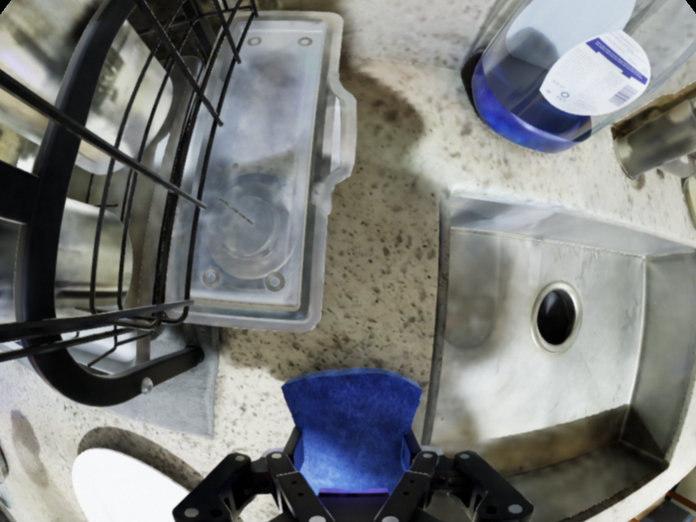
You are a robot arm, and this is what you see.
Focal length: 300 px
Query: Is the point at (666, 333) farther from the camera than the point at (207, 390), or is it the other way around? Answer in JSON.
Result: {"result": "point at (666, 333)"}
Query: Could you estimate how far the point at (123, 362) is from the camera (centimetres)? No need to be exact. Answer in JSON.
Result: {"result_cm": 16}
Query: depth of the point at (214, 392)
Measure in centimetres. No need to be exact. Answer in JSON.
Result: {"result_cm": 19}
